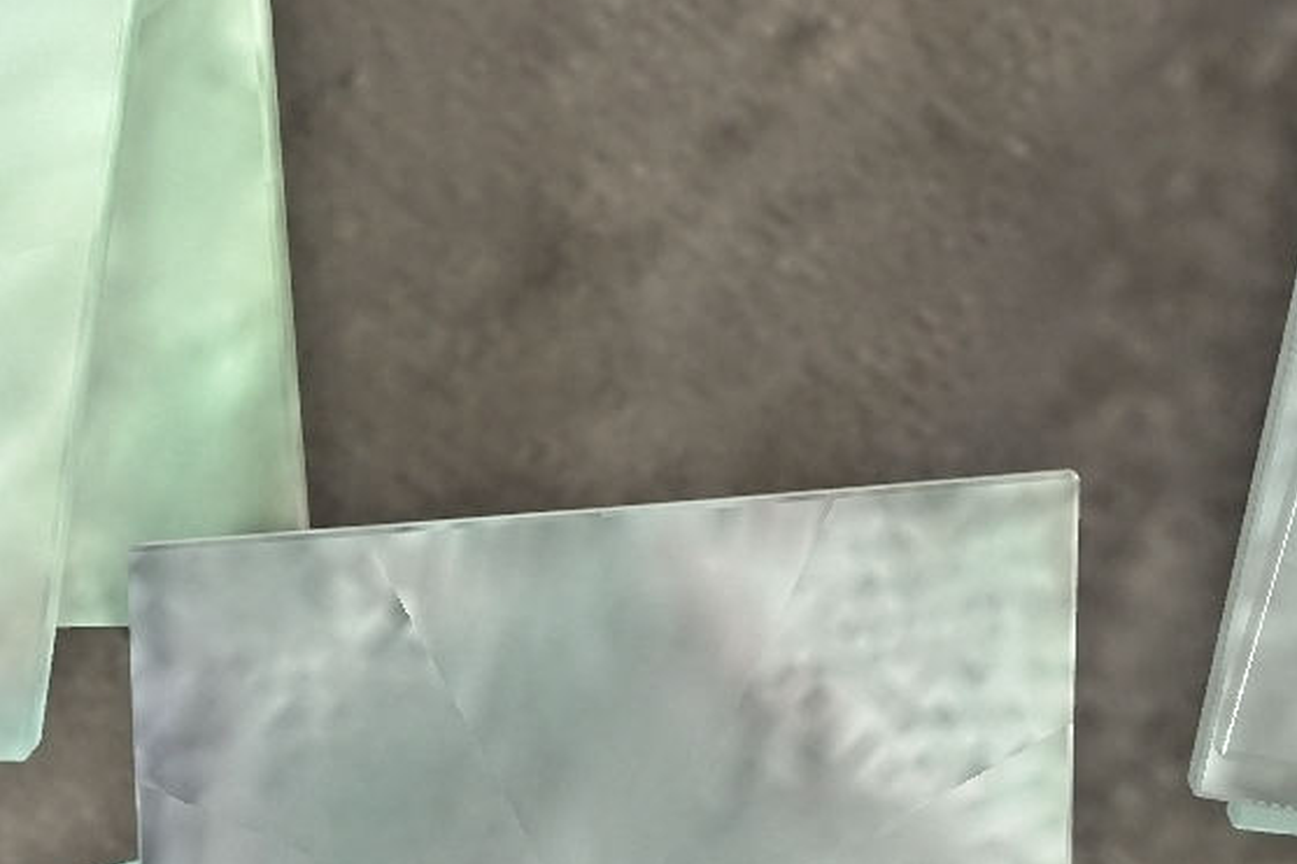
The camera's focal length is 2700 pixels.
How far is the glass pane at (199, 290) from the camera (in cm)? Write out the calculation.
Real size ≈ 1.3 cm
Opposite edges: (104, 277), (292, 303)
Size in the image = √((292 − 104)² + (303 − 277)²) = 190 px
Depth = focal length × real size / size in the image = 2700 × 1.3 / 190 = 18.5 cm
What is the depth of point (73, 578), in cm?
20.2
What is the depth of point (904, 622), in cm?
18.1
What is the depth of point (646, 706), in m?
0.183
